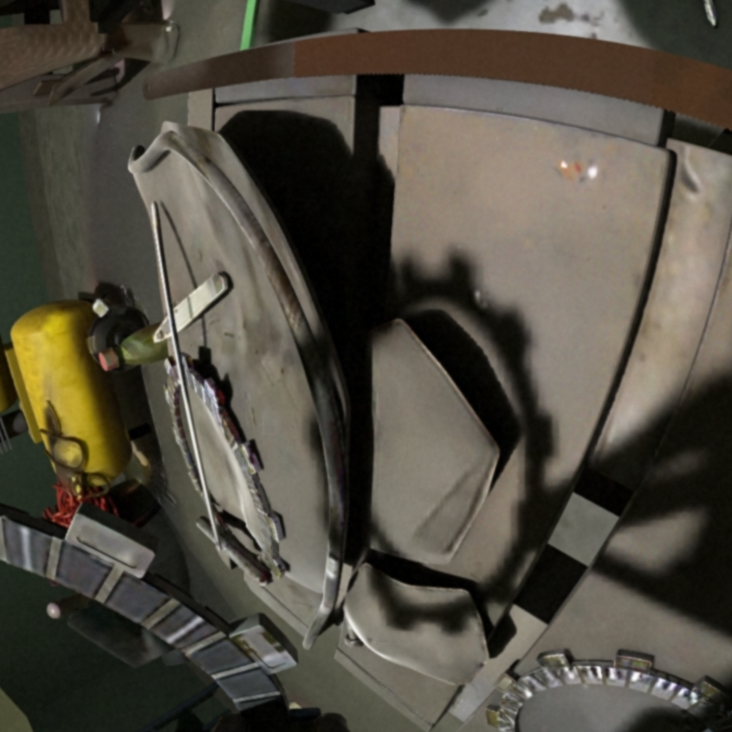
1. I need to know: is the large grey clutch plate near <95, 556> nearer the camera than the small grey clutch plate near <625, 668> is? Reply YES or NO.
YES.
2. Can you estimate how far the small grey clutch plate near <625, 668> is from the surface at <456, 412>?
About 10.0 cm.
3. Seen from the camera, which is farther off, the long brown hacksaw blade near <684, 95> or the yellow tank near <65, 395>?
The yellow tank.
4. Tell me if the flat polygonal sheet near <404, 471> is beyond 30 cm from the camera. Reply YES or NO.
NO.
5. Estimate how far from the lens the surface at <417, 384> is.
About 12.2 cm.
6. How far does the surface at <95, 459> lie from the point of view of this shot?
About 99.6 cm.
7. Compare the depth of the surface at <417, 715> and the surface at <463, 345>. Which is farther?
The surface at <417, 715>.
